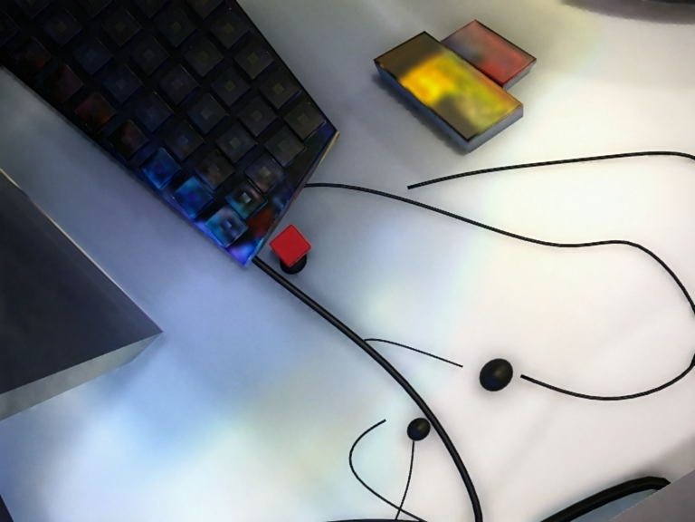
Straight-line distance, the small rectangular block at pixel (480, 116) to point (396, 490) (mm)? Digits only.
Answer:
175
Straight-line distance, point (352, 472) to point (442, 201) (mm)? Digits only.
Answer:
132
Straight-line distance, point (590, 317) to point (443, 261) (mm)? Digits only.
Answer:
71
Straight-line distance, point (108, 126) to point (318, 349) (mm)? Digits only.
Answer:
142
Please report the distance between the lens and the small rectangular block at pixel (480, 116). Answer in mm. Digits only.
Answer:
517
